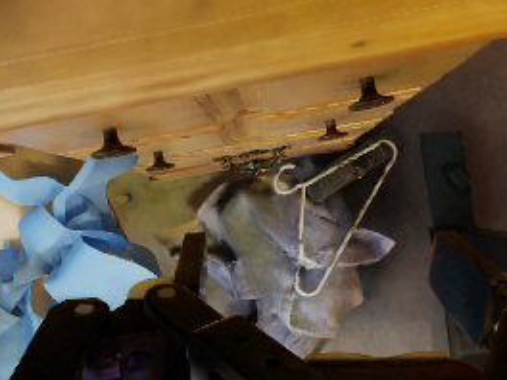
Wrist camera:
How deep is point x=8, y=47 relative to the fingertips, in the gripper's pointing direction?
91 mm forward.
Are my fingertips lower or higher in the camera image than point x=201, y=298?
The fingertips are higher in the camera image.
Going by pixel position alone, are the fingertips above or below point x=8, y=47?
In the image, the fingertips are below point x=8, y=47.
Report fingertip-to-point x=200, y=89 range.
Around 114 mm to point x=200, y=89.
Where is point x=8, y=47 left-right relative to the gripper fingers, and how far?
135 mm to the left to line up with point x=8, y=47.
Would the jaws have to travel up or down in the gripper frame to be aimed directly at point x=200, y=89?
For pointing at point x=200, y=89, the required vertical shift in the gripper's frame is up.
